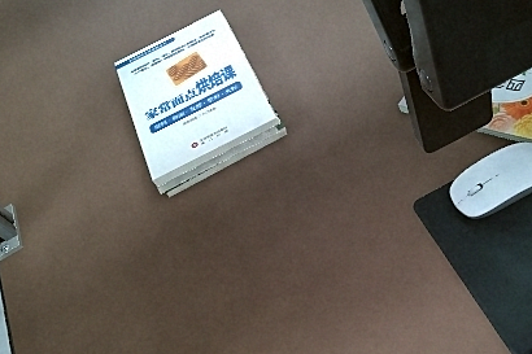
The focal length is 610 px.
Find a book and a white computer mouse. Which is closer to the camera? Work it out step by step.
Book: at (253, 148), depth ≈ 77.4 cm
White computer mouse: at (514, 173), depth ≈ 63.8 cm
Compare the depths: 63.8 < 77.4
Answer: white computer mouse
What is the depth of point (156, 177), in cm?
74.2
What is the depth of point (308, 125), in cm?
78.2
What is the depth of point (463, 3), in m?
0.104
